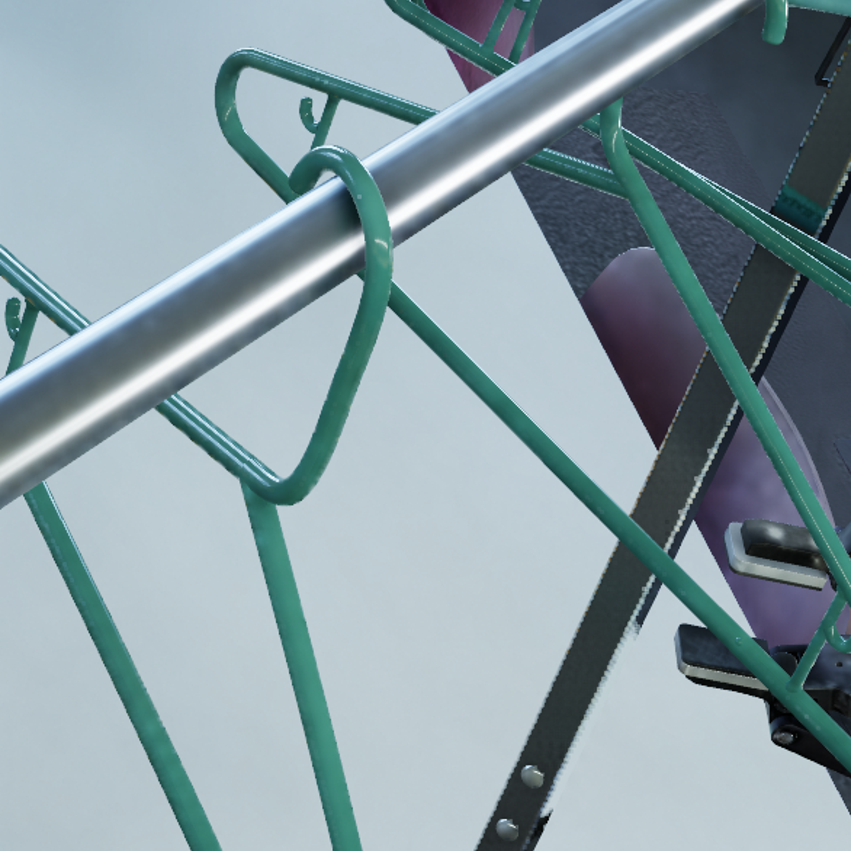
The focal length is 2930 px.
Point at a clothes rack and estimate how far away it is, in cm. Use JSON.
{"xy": [202, 296], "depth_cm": 73.2}
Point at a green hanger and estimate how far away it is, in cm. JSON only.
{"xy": [797, 702], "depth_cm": 103.9}
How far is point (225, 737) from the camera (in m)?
1.836
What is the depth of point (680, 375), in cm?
238.3
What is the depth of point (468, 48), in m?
1.288
